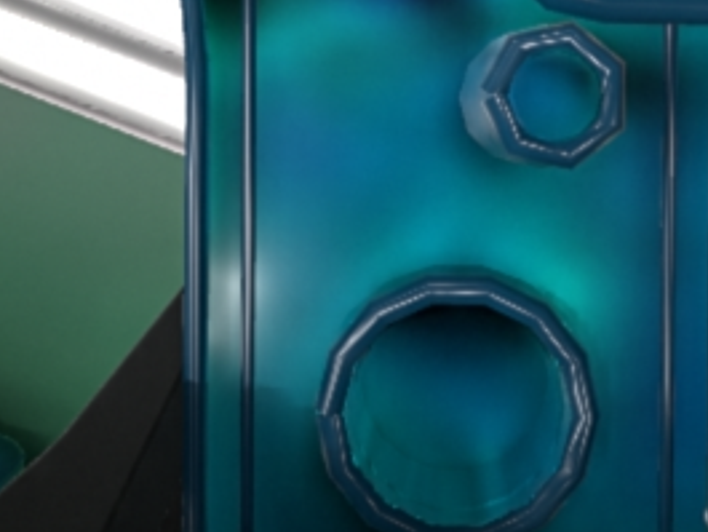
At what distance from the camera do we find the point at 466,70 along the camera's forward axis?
0.10m

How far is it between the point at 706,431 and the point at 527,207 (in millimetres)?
26

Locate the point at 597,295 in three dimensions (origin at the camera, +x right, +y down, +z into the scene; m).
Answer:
(0.022, 0.003, 0.106)

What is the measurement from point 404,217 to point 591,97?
1.24 inches

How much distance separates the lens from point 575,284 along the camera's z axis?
0.11m

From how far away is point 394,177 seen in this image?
0.11m

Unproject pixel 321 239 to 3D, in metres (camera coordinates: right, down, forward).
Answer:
(-0.003, -0.003, 0.107)

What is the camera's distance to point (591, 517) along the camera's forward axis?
109 mm

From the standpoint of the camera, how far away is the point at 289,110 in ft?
0.35

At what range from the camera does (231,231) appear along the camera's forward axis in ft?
0.35

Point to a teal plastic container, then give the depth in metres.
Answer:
(535,212), 0.106 metres

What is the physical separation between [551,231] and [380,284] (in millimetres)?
16

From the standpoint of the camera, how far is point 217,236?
0.354 ft

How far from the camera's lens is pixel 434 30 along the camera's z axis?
0.10 meters
